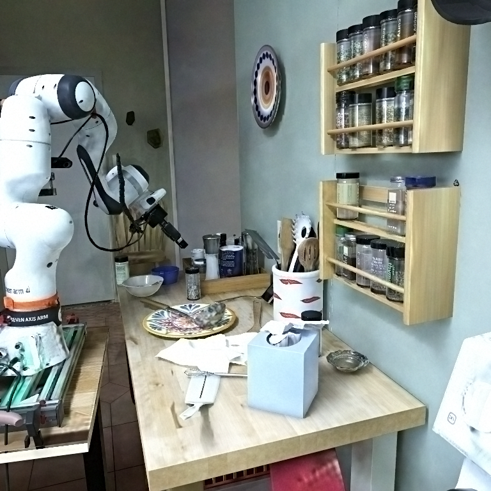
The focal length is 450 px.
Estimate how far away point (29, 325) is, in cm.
105.2
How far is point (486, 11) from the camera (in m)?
0.536
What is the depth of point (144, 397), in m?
0.926
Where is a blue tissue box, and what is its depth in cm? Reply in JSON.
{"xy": [272, 389], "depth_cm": 85.3}
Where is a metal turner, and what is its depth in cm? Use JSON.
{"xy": [254, 234], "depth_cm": 129.8}
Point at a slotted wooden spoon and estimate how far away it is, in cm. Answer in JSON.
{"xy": [307, 243], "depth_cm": 112.5}
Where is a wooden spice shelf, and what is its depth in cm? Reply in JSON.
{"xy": [436, 53], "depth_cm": 69.0}
